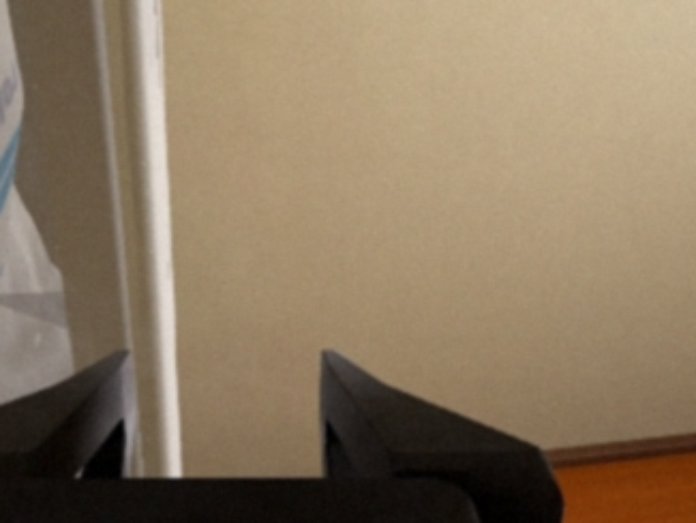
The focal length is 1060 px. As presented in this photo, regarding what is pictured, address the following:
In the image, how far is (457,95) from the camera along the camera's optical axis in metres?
1.742

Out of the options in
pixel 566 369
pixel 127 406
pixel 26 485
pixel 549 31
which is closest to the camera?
pixel 26 485

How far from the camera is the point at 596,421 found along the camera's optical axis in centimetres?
205.3

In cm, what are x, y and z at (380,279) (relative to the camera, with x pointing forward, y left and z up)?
(183.6, -5.3, -3.1)

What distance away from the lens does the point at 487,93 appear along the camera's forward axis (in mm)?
1753

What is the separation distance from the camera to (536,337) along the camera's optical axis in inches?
76.86

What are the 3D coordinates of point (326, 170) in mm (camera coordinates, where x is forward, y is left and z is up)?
(1739, 36, 149)

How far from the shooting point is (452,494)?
0.396ft

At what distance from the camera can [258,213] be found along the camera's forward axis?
1739 mm

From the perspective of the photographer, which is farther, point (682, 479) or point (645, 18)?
point (682, 479)

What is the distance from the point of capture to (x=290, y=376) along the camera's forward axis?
186.7 centimetres

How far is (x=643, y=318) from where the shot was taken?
198.8cm

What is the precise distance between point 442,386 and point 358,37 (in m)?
0.659

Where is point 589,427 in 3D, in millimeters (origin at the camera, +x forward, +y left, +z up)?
(2055, -452, -312)

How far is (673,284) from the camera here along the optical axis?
6.479 ft

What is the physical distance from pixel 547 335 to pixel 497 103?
1.474ft

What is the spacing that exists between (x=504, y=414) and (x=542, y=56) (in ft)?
2.175

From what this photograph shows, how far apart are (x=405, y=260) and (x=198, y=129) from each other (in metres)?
0.428

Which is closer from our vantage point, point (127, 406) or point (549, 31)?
point (127, 406)

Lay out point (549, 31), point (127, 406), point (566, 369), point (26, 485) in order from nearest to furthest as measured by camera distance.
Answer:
point (26, 485) → point (127, 406) → point (549, 31) → point (566, 369)

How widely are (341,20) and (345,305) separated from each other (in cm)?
48.8

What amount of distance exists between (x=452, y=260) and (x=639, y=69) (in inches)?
17.23

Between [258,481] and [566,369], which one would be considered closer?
[258,481]
